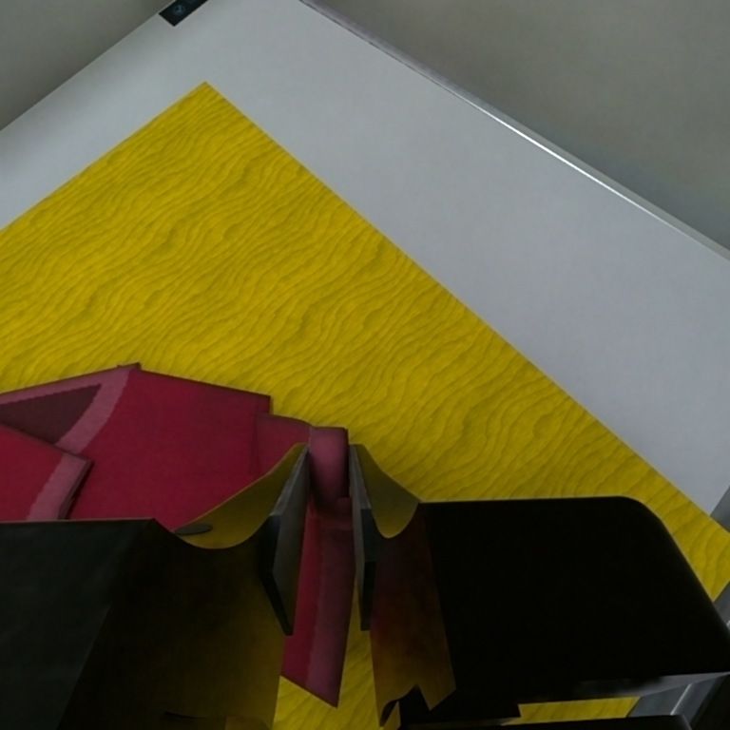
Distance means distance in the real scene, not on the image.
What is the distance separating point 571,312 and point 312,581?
0.27 m

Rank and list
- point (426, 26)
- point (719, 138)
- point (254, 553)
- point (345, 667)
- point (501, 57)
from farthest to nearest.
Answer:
1. point (426, 26)
2. point (501, 57)
3. point (719, 138)
4. point (345, 667)
5. point (254, 553)

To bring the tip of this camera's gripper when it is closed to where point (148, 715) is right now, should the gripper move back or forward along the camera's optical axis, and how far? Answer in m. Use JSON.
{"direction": "back", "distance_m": 0.105}

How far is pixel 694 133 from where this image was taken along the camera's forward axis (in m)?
0.31

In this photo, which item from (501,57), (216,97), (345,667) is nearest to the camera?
(345,667)

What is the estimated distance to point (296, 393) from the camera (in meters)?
0.21

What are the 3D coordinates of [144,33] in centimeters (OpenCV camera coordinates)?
(-24.3, -36.5, 41.8)

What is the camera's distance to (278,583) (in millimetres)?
78

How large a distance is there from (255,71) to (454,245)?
0.28 metres

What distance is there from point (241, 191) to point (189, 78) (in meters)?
0.26

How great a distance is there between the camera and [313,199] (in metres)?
0.24

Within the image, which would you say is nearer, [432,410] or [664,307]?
[432,410]

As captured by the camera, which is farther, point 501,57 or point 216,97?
point 501,57

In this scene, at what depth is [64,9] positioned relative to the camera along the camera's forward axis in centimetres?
37.2

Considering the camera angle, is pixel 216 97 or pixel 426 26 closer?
pixel 216 97

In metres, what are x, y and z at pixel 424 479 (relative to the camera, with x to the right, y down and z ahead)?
(0.030, 0.059, 0.194)

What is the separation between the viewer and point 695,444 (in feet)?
0.89

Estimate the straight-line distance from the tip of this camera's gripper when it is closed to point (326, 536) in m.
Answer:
0.04

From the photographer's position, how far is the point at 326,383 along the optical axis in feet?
0.69

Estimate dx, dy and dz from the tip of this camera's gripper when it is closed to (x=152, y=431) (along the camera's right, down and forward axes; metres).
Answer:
(-0.099, 0.009, 0.064)

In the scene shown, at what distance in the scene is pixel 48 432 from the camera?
202 mm

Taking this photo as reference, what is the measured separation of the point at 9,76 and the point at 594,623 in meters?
0.59

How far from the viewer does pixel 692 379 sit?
284 mm

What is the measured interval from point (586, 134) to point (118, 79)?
48.3 cm

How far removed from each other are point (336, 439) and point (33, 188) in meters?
0.44

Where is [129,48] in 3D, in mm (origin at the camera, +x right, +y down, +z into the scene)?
(-256, -344, 413)

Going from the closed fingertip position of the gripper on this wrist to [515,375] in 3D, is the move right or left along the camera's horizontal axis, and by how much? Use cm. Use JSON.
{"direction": "right", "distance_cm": 9.5}
